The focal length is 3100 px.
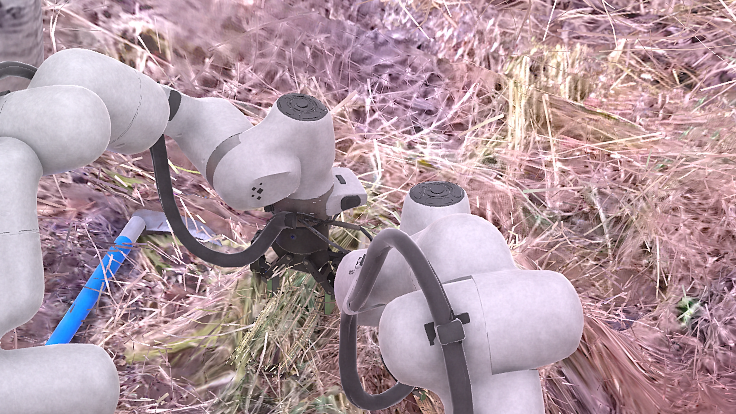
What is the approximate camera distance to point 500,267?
3400mm

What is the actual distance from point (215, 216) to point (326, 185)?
425mm

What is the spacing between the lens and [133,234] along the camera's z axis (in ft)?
14.745

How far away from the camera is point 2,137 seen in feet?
12.413

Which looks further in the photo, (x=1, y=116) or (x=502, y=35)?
(x=502, y=35)

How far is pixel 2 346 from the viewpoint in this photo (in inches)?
171.22

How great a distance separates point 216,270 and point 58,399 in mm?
666

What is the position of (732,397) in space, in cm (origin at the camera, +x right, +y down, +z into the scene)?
(50.4, 26.3, 428.7)

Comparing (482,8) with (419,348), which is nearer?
(419,348)

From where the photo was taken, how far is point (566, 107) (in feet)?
15.621

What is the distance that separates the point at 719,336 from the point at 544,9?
788 mm

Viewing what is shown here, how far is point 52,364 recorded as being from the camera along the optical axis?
12.249 ft

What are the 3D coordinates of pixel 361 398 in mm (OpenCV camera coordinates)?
(-8, 233, 3781)

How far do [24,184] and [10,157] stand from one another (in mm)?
37

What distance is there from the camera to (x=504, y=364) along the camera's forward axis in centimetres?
334.8

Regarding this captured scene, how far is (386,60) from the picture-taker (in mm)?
4919

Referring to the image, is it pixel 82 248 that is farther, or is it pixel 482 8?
pixel 482 8
